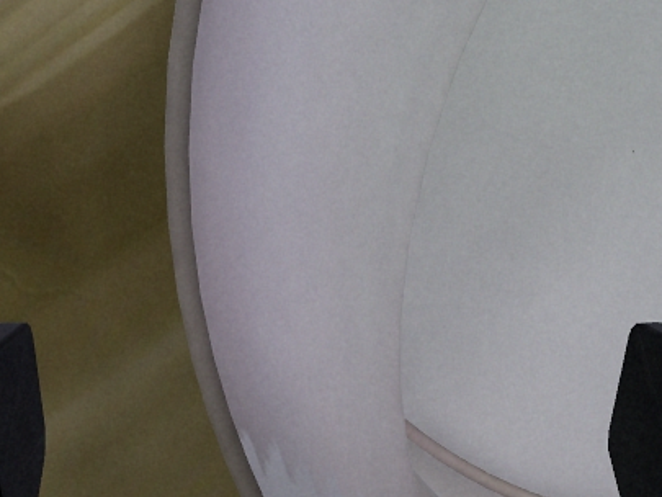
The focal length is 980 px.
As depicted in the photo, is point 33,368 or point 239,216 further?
point 239,216

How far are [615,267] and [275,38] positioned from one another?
13.6 centimetres

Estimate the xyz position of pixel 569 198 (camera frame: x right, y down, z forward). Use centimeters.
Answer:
(5.2, -1.1, 21.6)

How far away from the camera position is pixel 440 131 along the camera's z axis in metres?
0.213

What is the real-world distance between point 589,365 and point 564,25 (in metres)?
0.074

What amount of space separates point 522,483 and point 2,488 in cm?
16.6

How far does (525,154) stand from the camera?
0.215m

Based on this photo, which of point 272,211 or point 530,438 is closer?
point 272,211

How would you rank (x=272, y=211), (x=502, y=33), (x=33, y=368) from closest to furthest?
1. (x=33, y=368)
2. (x=272, y=211)
3. (x=502, y=33)

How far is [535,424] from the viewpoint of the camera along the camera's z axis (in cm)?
22.2

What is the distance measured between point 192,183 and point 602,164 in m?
0.131

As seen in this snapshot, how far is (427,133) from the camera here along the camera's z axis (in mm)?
106

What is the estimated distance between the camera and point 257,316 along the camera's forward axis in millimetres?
110

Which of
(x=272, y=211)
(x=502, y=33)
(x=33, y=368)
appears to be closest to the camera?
(x=33, y=368)

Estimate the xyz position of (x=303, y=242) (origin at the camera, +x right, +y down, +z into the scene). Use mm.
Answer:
(-3, -1, 107)

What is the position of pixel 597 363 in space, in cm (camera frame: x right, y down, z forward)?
(5.9, 2.5, 22.1)

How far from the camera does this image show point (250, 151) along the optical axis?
10.6 cm

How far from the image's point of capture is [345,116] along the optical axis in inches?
4.09

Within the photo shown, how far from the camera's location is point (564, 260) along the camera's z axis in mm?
218

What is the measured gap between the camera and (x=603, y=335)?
0.723 ft
